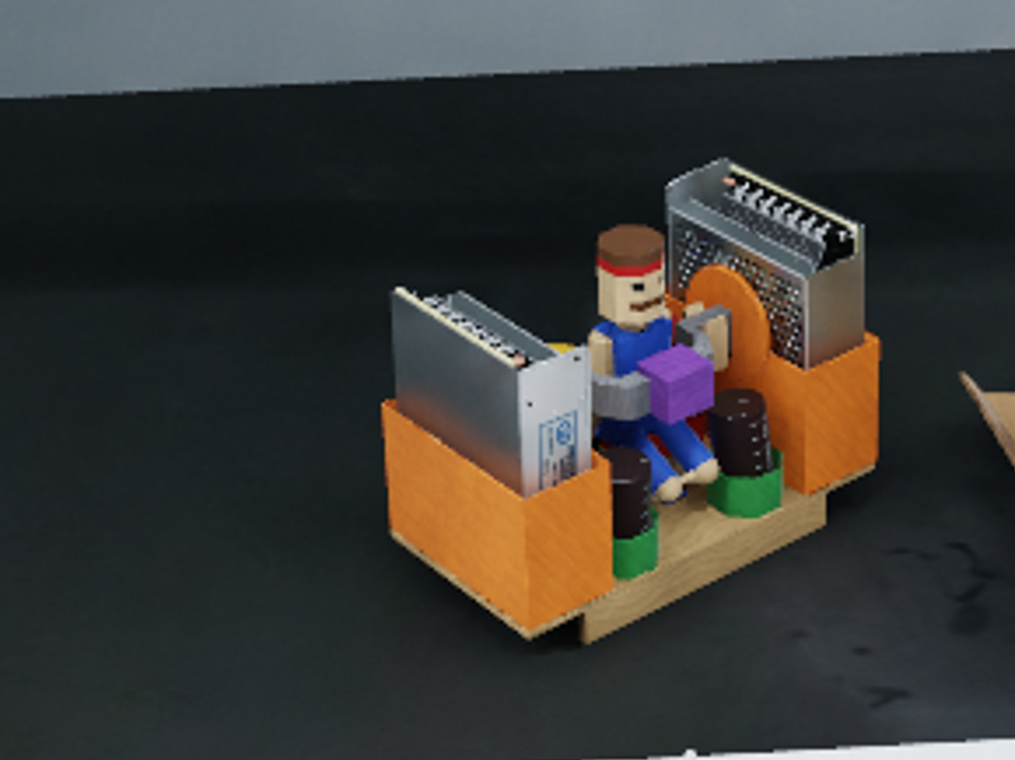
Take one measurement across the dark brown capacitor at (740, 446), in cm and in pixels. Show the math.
Real span ≈ 4.3 cm
Endpoints: (734, 389), (744, 479)
Span in pixels = √((744 − 734)² + (479 − 389)²) = 91 px
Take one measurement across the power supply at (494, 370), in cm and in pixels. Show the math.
Real span ≈ 6.3 cm
Endpoints: (458, 454), (515, 326)
Span in pixels = √((515 − 458)² + (454 − 326)²) = 140 px
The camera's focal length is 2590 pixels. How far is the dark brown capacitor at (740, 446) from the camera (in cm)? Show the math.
Distance from the camera = focal length × real span / span in pixels = 2590 × 4.3 / 91 = 122.4 cm
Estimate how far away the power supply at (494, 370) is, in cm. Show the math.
Distance from the camera = focal length × real span / span in pixels = 2590 × 6.3 / 140 = 116.5 cm
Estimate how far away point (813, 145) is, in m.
1.663
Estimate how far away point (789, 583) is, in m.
1.229
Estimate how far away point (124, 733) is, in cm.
114.4
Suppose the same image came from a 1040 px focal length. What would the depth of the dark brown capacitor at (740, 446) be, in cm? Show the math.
Distance from the camera = focal length × real span / span in pixels = 1040 × 4.3 / 91 = 49.1 cm
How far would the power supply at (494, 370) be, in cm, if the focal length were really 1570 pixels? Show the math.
Distance from the camera = focal length × real span / span in pixels = 1570 × 6.3 / 140 = 70.7 cm
